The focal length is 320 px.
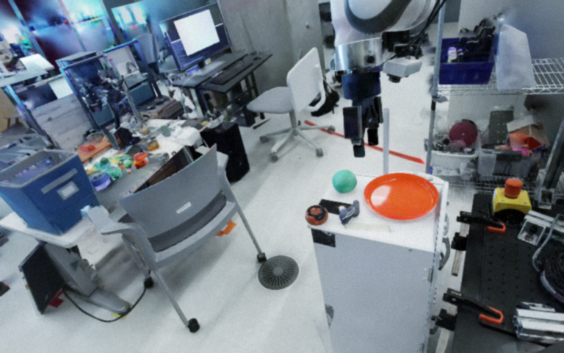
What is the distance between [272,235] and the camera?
199.3 cm

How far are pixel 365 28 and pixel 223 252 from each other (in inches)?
66.41

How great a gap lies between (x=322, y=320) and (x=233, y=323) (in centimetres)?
42.7

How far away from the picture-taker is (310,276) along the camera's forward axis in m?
1.69

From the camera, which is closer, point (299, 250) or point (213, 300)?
point (213, 300)

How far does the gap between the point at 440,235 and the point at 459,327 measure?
0.612 ft

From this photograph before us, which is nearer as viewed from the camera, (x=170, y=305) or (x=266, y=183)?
(x=170, y=305)

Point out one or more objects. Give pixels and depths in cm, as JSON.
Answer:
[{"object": "green rounded toy", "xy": [344, 181], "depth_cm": 87.4}, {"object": "orange plate", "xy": [398, 190], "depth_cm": 87.0}, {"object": "yellow stop box", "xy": [510, 198], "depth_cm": 84.0}, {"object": "brown toy doughnut", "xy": [321, 215], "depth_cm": 80.7}, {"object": "dark grey plushie", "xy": [345, 215], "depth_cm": 78.4}]

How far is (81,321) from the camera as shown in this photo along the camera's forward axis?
1.72 meters

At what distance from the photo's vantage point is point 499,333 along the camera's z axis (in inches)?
25.05

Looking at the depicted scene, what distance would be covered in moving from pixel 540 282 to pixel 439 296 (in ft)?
2.84

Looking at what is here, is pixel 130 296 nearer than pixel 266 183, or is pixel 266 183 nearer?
pixel 130 296

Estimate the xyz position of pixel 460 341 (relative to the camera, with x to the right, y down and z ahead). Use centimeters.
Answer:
(35.4, 32.7, 63.7)

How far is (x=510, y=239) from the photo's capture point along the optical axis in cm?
79.7

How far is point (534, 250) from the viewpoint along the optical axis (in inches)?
29.90

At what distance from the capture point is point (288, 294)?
1.63 metres

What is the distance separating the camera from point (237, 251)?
76.13 inches

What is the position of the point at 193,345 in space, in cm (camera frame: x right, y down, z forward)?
(-41.2, 78.4, 149.5)
